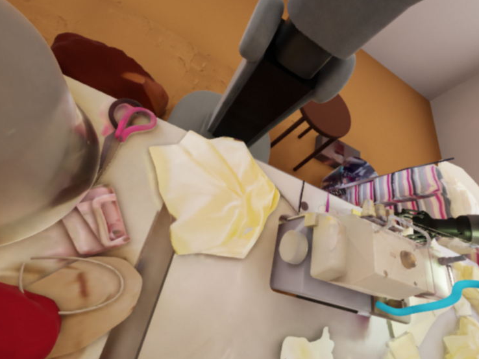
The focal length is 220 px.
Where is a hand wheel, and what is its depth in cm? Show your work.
Pixel: (289, 246)
Opposite edges: (288, 262), (298, 232)
Span in pixels = √((298 - 288)² + (262 - 232)²) = 32 px
Actual span ≈ 6.2 cm
Distance = focal length · actual span / span in pixels = 220 · 6.2 / 32 = 42.6 cm
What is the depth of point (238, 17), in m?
1.851
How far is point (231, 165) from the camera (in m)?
0.515
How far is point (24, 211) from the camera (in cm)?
28.9
